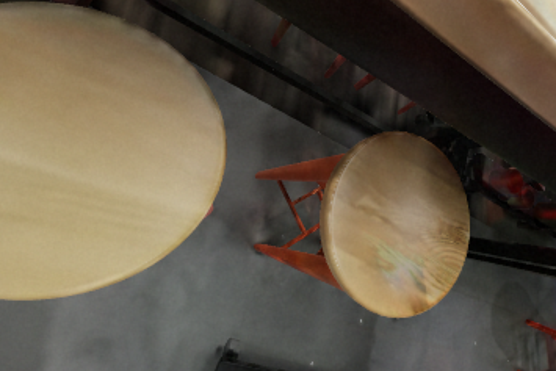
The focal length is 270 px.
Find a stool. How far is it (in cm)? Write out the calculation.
Location: (411, 249)
Opposite edges: (361, 140), (361, 306)
Span in pixels = 306 − 140 = 166 px
Actual span ≈ 26.9 cm
Depth = focal length × actual span ÷ span in pixels = 270 × 26.9 ÷ 166 = 43.8 cm
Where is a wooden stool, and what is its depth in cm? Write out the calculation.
Location: (77, 152)
Opposite edges: (72, 5), (72, 295)
Span in pixels = 295 − 5 = 290 px
Actual span ≈ 32.5 cm
Depth = focal length × actual span ÷ span in pixels = 270 × 32.5 ÷ 290 = 30.3 cm
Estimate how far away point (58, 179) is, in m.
0.288
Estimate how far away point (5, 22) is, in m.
0.285
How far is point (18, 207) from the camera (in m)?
0.272
